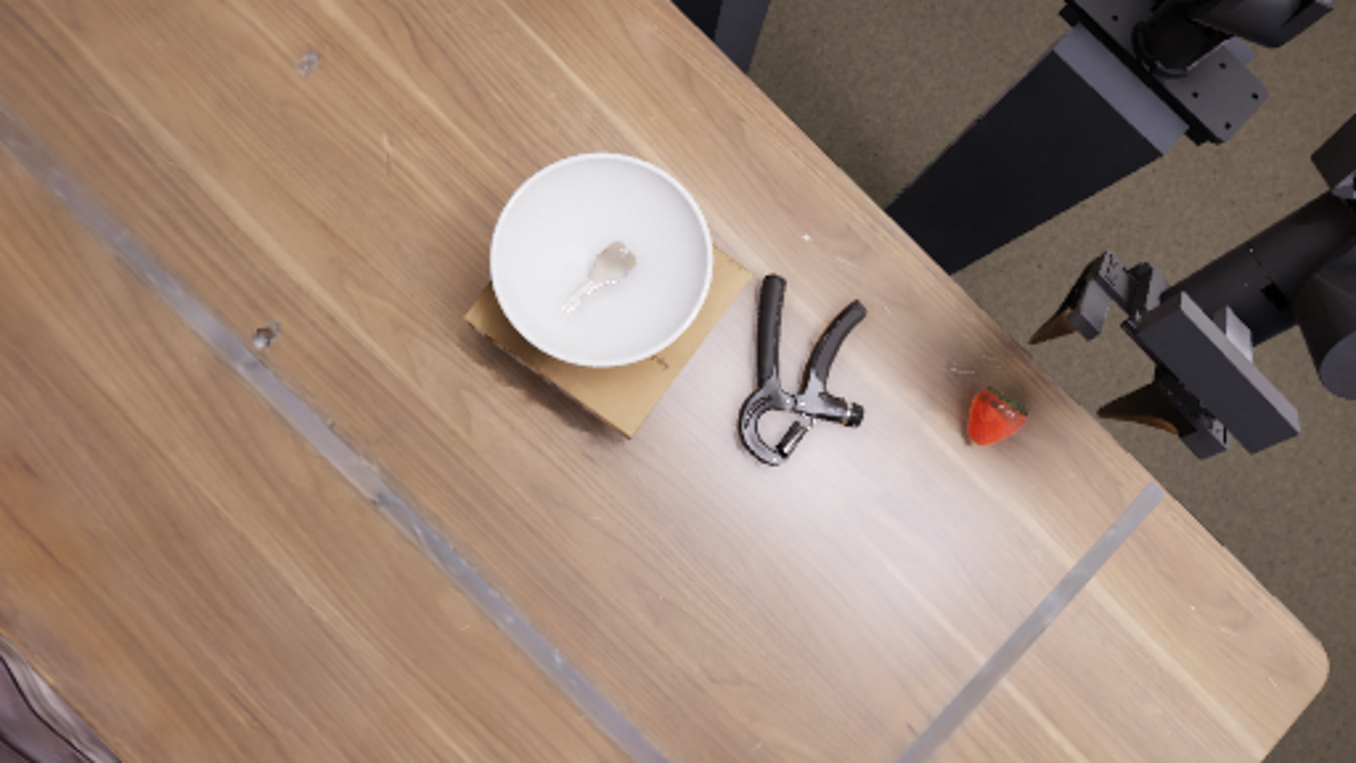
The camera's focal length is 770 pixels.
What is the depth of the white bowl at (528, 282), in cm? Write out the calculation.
Actual size ≈ 14.4 cm
Opposite edges: (490, 259), (712, 259)
Apparent size = 712 - 490 = 222 px
Depth = focal length · actual size / apparent size = 770 · 14.4 / 222 = 49.9 cm
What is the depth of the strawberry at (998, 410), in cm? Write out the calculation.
Actual size ≈ 4.3 cm
Opposite edges: (998, 390), (998, 442)
Apparent size = 442 - 390 = 52 px
Depth = focal length · actual size / apparent size = 770 · 4.3 / 52 = 63.7 cm
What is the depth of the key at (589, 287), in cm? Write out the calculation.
Actual size ≈ 6.5 cm
Opposite edges: (565, 312), (628, 249)
Apparent size = √((628 - 565)² + (312 - 249)²) = 89 px
Depth = focal length · actual size / apparent size = 770 · 6.5 / 89 = 56.2 cm
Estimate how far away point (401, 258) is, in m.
0.645
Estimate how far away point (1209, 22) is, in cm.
59.9
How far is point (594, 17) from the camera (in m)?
0.678
